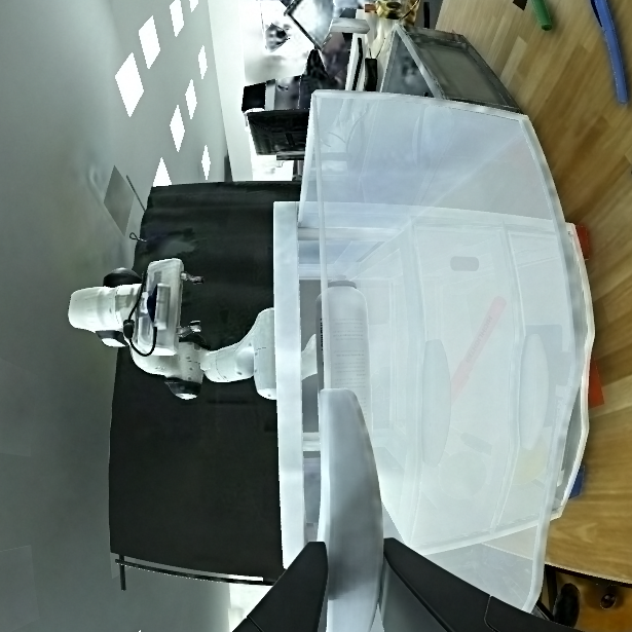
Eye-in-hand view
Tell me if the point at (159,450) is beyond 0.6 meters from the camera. yes
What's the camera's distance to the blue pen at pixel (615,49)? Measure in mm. 175 millimeters
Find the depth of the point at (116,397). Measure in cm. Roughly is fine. 119 centimeters
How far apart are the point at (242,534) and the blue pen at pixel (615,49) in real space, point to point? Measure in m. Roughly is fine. 1.41 meters
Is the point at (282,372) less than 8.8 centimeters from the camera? no
